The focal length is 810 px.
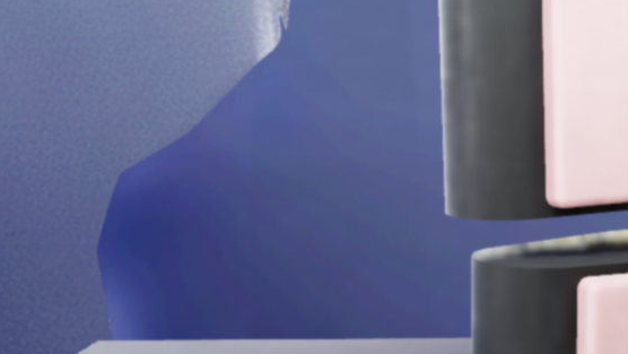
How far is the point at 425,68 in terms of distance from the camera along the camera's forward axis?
35.6cm

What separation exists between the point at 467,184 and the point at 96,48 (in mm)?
314

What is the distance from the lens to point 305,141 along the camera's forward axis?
33.8 centimetres

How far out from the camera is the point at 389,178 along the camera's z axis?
330 millimetres

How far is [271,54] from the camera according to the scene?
0.356 metres

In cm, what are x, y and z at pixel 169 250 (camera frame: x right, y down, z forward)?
(-5.5, 2.8, 32.3)

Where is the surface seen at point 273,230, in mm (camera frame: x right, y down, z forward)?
(-15, 21, 320)

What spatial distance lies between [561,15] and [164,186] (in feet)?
0.892

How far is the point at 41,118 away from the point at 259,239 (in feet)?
0.374

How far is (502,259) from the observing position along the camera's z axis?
8.5cm

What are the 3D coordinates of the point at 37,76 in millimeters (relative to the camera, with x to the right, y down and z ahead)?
(-120, -44, 370)

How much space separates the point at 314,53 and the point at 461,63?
0.278m

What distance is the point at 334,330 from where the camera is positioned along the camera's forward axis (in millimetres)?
302

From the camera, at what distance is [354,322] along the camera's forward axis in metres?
0.303

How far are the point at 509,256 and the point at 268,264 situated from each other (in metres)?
0.232

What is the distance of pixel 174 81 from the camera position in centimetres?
35.8

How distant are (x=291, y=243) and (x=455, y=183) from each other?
0.234m

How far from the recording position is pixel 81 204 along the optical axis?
1.113ft
